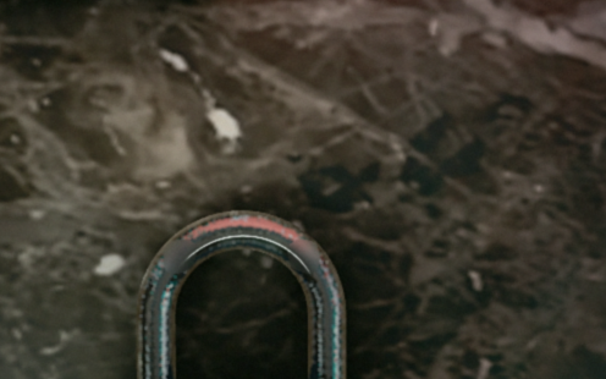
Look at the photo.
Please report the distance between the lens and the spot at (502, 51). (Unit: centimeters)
Estimated at 11.0 centimeters.
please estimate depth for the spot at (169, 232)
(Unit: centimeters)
About 10.3 centimeters.
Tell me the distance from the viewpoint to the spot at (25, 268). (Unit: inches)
I'd say 3.9 inches.
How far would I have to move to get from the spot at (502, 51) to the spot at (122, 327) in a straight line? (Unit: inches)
Best guess: 3.0 inches.
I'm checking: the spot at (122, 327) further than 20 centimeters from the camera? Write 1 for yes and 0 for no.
0
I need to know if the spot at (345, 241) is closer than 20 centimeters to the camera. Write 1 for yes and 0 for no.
1
